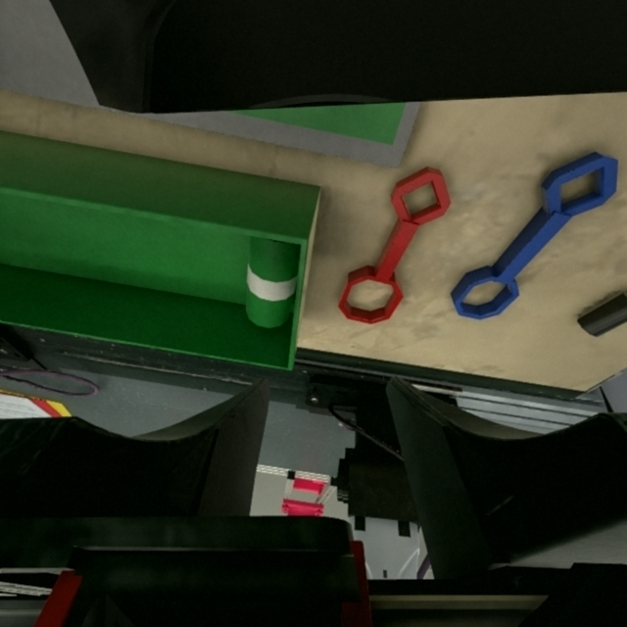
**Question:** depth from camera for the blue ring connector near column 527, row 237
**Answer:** 19.7 centimeters or so.

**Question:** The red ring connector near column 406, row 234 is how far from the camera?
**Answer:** Maybe 20.1 centimeters.

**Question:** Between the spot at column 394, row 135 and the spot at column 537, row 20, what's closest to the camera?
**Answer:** It's the spot at column 537, row 20.

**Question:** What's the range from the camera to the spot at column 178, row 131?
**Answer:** I'd estimate 18.3 centimeters.

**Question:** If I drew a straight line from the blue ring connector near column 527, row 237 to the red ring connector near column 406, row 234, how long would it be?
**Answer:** I get 8.5 centimeters.

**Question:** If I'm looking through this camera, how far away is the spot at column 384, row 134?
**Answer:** The camera is 16.2 centimeters from the spot at column 384, row 134.

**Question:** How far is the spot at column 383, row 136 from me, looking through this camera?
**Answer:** The depth is 16.3 centimeters.

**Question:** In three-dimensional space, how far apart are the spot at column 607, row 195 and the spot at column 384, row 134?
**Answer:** They're about 14.2 centimeters apart.

